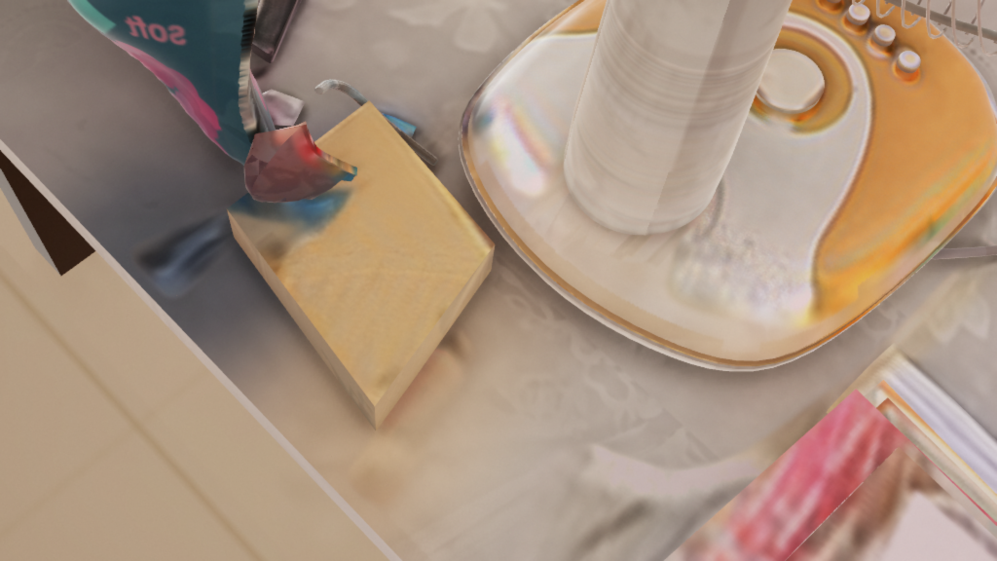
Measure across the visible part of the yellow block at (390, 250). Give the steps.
Real size ≈ 9.9 cm
Edge pixels: (296, 323), (457, 200)
Size in the image = √((457 − 296)² + (323 − 200)²) = 203 px
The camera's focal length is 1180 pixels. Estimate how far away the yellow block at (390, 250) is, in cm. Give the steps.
Distance from the camera = focal length × real size ÷ size in the image = 1180 × 9.9 ÷ 203 = 57.5 cm
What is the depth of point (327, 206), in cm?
57.7
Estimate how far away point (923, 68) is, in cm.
61.8
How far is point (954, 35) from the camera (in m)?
0.481
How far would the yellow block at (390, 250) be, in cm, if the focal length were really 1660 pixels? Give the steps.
Distance from the camera = focal length × real size ÷ size in the image = 1660 × 9.9 ÷ 203 = 81.0 cm
